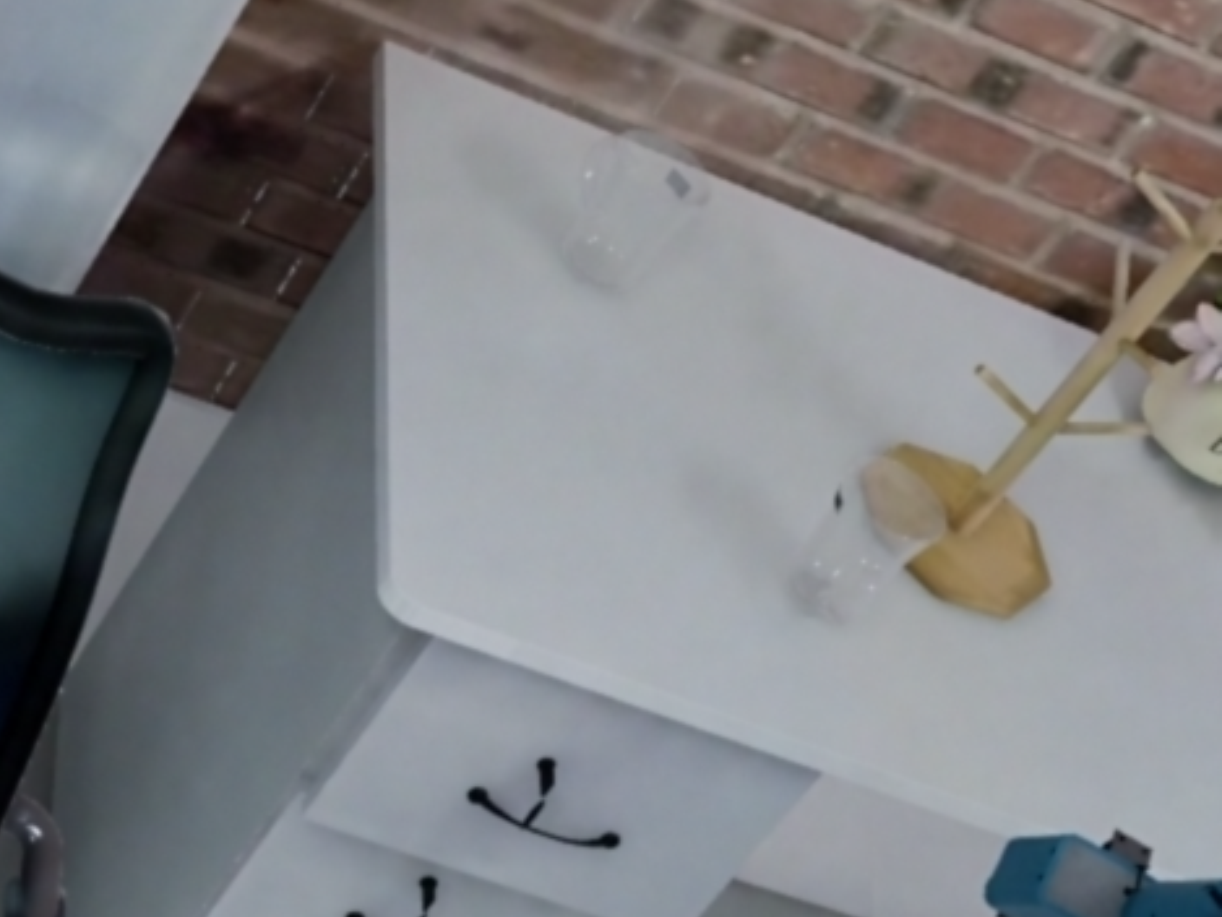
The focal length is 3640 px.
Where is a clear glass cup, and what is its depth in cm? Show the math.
Position in the image: (618, 220)
Edge pixels: (568, 262), (679, 143)
Size in pixels = √((679 - 568)² + (262 - 143)²) = 163 px
Physical size ≈ 11.9 cm
Depth = focal length × physical size / size in pixels = 3640 × 11.9 / 163 = 265.7 cm
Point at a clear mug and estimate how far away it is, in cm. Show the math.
Position in the image: (884, 496)
Edge pixels: (794, 600), (918, 476)
Size in pixels = √((918 - 794)² + (600 - 476)²) = 175 px
Physical size ≈ 12.2 cm
Depth = focal length × physical size / size in pixels = 3640 × 12.2 / 175 = 253.8 cm
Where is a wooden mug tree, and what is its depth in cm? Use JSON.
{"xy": [986, 569], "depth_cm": 268.8}
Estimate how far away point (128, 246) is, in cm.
293.6
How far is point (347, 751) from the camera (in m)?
2.501
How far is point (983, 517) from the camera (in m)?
2.688
